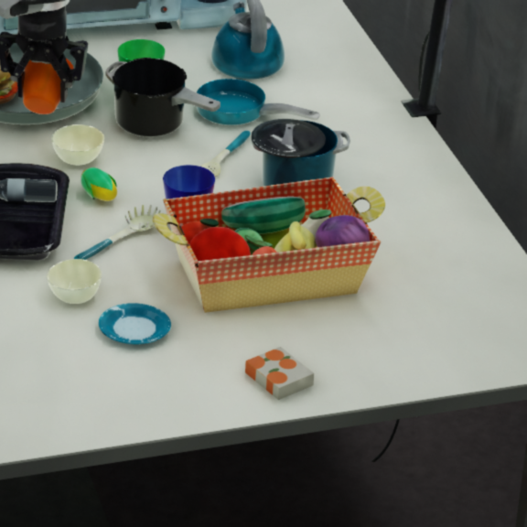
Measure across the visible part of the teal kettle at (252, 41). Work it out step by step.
Actual size ≈ 12.0 cm
Edge pixels: (214, 64), (276, 27)
Size in pixels = √((276 − 214)² + (64 − 27)²) = 72 px
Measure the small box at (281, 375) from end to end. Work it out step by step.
Actual size ≈ 7.9 cm
Edge pixels: (257, 356), (301, 390)
Size in pixels = √((301 − 257)² + (390 − 356)²) = 56 px
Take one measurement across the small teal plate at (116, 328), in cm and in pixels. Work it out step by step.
Actual size ≈ 10.1 cm
Edge pixels: (98, 323), (171, 323)
Size in pixels = 171 − 98 = 73 px
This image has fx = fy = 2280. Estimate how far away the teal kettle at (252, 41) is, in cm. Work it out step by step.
Distance from the camera = focal length × actual size / size in pixels = 2280 × 12.0 / 72 = 380.0 cm
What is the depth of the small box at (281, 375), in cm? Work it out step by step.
Distance from the camera = focal length × actual size / size in pixels = 2280 × 7.9 / 56 = 321.6 cm
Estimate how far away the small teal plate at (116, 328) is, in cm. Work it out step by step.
Distance from the camera = focal length × actual size / size in pixels = 2280 × 10.1 / 73 = 315.5 cm
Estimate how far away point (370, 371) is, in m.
3.122
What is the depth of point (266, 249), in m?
3.226
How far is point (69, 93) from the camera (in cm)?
376.1
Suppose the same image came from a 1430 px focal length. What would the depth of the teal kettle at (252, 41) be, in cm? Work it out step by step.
Distance from the camera = focal length × actual size / size in pixels = 1430 × 12.0 / 72 = 238.3 cm
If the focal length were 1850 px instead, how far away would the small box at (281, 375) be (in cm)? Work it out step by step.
Distance from the camera = focal length × actual size / size in pixels = 1850 × 7.9 / 56 = 261.0 cm
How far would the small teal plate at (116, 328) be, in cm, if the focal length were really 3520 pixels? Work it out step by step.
Distance from the camera = focal length × actual size / size in pixels = 3520 × 10.1 / 73 = 487.0 cm
